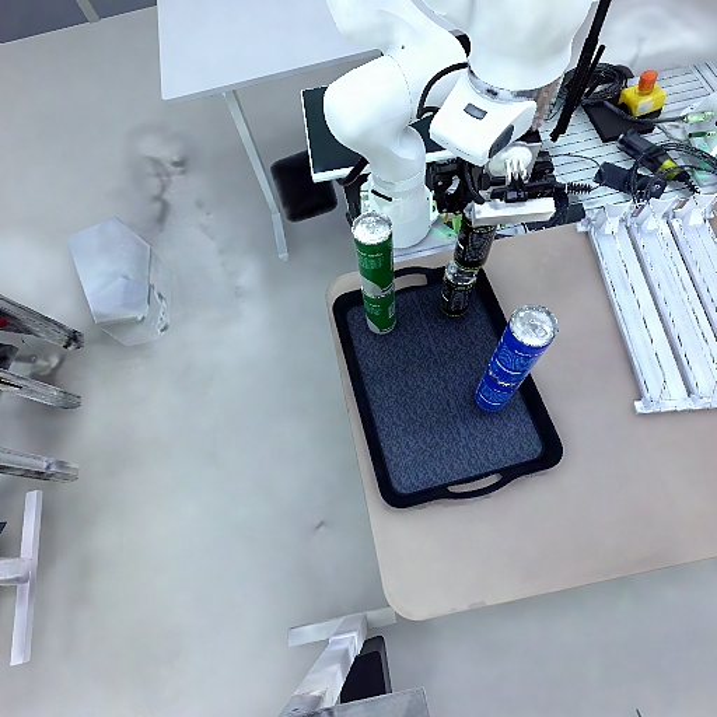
camera to the point at (233, 53) distance pls
In feet, please. Just the number.
4.0
Camera distance of the blue water can at (492, 399)? In feet, please. Just the number.
2.2
In three-dimensional space, how far apart are the black soda can at (460, 284) and the emergency stop button at (642, 98)? In feet, please. Just the number.
2.7
Tell me which of the black soda can at (460, 284) and the green soda can at (369, 261) is more distant from the lens.
black soda can
does the camera sit more than 6.7ft from the emergency stop button at (642, 98)
Return a boolean.
false
depth from camera for the point at (63, 695)
In feet, please. Just the number.
4.7
Is the point at (206, 426) or is the point at (203, 639) the farther one from the camera?
point at (206, 426)
the camera and the point at (354, 528) more than 2ft apart? Return a boolean.
true
